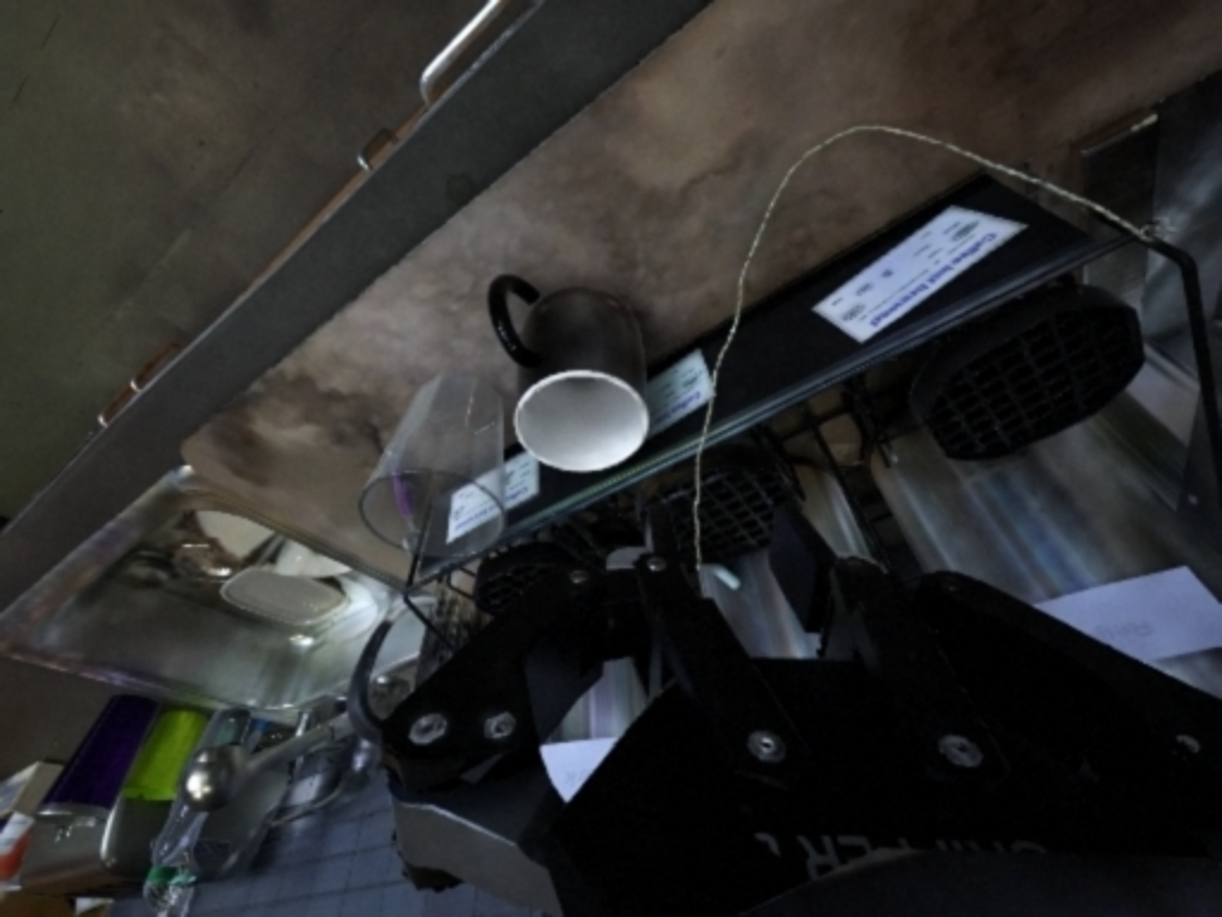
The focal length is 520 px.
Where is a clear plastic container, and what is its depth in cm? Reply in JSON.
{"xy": [409, 509], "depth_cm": 38.3}
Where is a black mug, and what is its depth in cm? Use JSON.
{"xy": [578, 359], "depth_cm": 29.6}
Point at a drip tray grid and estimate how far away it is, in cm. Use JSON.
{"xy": [1041, 388], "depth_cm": 29.9}
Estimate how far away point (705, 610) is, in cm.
9.7
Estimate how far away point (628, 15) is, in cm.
25.9
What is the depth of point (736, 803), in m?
0.068
